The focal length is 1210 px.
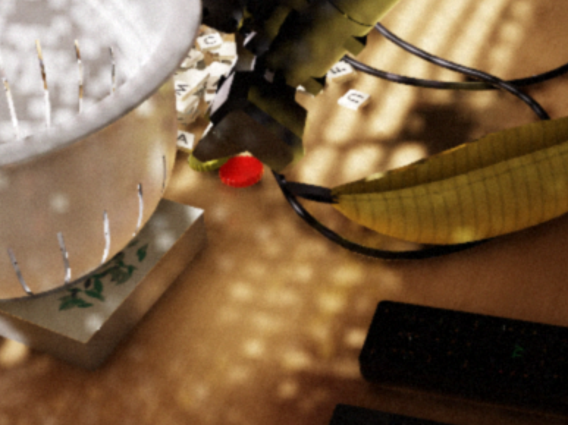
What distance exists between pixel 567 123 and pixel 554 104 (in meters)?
0.116

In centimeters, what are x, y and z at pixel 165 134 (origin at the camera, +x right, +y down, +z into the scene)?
(-7.0, -4.6, 70.8)

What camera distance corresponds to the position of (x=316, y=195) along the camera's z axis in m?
0.738

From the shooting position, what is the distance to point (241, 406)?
698 mm

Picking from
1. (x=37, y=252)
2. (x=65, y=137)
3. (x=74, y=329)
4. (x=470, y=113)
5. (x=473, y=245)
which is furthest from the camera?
(x=470, y=113)

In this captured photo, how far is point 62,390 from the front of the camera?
721 millimetres

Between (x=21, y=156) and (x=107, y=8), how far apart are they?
0.216 m

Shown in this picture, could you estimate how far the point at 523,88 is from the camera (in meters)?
0.913

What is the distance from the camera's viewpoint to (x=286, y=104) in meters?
0.762

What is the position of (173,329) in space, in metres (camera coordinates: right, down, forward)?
(-0.069, 0.073, 0.752)

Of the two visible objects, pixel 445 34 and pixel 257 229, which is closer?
pixel 257 229

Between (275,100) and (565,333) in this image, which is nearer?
(565,333)

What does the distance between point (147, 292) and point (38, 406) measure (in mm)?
100

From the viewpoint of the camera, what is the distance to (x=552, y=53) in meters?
0.945

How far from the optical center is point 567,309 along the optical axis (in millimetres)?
732

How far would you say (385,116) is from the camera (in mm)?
903

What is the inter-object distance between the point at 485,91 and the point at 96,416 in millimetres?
397
